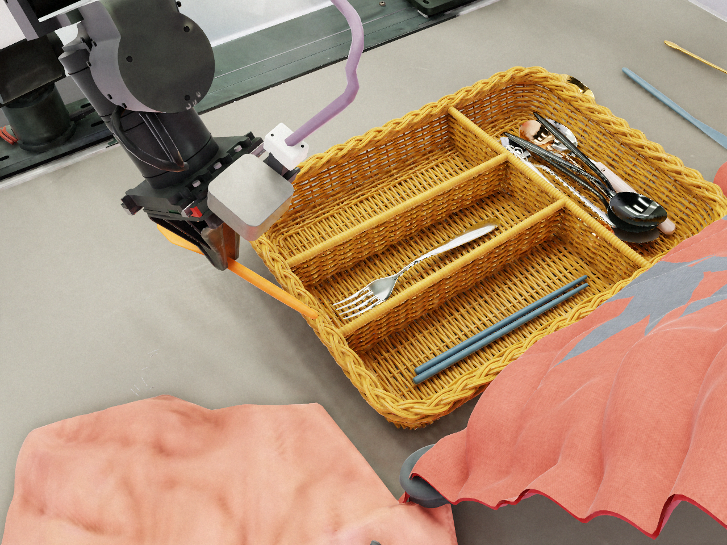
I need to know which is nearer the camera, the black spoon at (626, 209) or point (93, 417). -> Point (93, 417)
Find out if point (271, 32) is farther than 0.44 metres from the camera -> Yes
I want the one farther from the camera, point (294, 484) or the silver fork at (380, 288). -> The silver fork at (380, 288)
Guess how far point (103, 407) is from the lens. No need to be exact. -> About 0.60 metres
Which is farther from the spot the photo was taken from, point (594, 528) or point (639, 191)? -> Point (639, 191)
